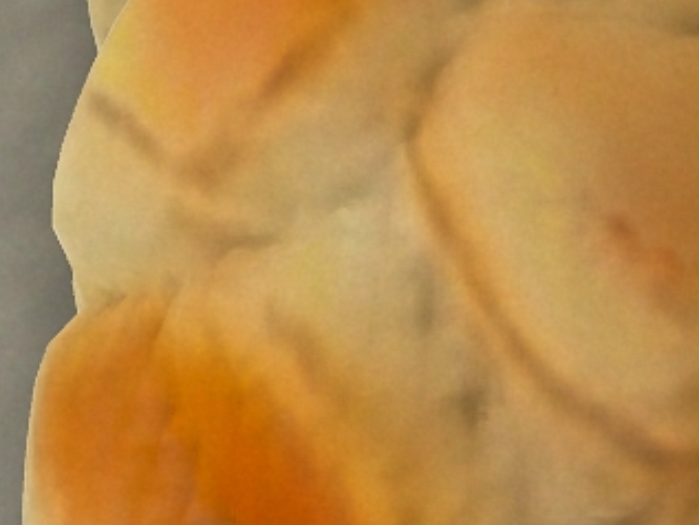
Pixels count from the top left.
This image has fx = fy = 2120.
1. The spot at (389, 495) — depth?
A. 30.0 cm
B. 13.9 cm
C. 20.4 cm
D. 44.2 cm
B. 13.9 cm
2. the depth at the spot at (36, 98)?
A. 10.5 cm
B. 18.9 cm
B. 18.9 cm
3. Find the distance between the spot at (36, 98) and the spot at (188, 219).
A. 4.3 cm
B. 9.5 cm
A. 4.3 cm
4. So how far away from us is the spot at (662, 58) in this picture?
A. 7.1 cm
B. 55.1 cm
C. 14.0 cm
D. 27.8 cm
C. 14.0 cm
5. If I'm looking through this camera, how far away is the spot at (188, 219)?
A. 15.0 cm
B. 63.1 cm
C. 24.2 cm
D. 39.1 cm
A. 15.0 cm
6. What's the distance between the spot at (87, 173) and the spot at (662, 58)?
A. 1.4 cm
B. 2.5 cm
C. 7.5 cm
D. 4.3 cm
D. 4.3 cm
7. Work out how far the spot at (389, 495) is from the spot at (589, 305).
A. 8.7 cm
B. 1.8 cm
C. 0.8 cm
D. 4.0 cm
B. 1.8 cm
